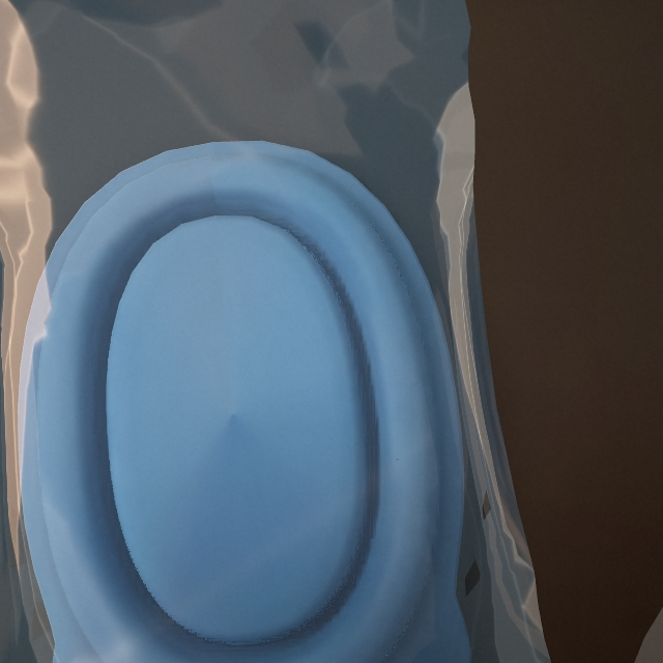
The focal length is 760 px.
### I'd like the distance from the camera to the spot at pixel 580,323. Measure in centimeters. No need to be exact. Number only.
18

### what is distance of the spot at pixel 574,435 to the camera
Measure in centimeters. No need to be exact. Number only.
17

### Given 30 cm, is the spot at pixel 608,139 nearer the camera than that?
yep

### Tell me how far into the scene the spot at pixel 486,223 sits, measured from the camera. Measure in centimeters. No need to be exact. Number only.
18

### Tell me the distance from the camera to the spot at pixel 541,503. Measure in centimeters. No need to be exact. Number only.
17

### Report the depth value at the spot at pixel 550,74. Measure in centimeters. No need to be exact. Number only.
19

